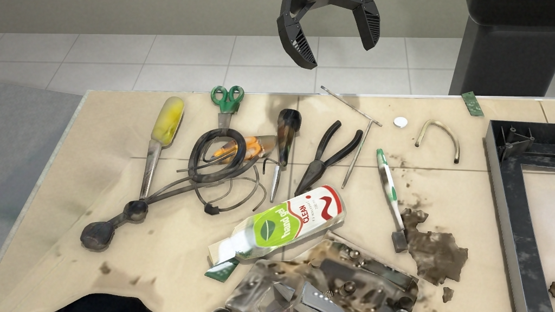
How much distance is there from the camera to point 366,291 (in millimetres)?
600

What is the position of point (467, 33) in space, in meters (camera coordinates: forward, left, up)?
(1.077, -0.409, 0.263)

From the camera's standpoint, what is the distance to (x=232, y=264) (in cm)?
65.0

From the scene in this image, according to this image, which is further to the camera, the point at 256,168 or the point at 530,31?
the point at 530,31

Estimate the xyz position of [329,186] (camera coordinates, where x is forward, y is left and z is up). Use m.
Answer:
(0.684, -0.071, -0.041)

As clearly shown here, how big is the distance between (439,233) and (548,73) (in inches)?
22.43

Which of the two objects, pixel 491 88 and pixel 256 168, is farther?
pixel 491 88

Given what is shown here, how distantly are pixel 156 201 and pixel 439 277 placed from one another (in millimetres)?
399

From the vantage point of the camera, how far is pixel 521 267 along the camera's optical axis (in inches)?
24.57

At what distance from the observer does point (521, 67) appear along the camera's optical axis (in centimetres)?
102.4

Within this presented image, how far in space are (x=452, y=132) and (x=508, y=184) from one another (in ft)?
0.38

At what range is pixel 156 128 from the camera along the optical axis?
78.3cm

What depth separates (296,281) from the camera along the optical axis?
1.990 feet

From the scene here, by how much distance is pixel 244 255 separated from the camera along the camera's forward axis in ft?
2.08

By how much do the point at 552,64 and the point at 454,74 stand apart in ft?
0.72

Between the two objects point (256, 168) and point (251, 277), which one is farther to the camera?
point (256, 168)

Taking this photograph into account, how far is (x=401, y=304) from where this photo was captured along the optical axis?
577mm
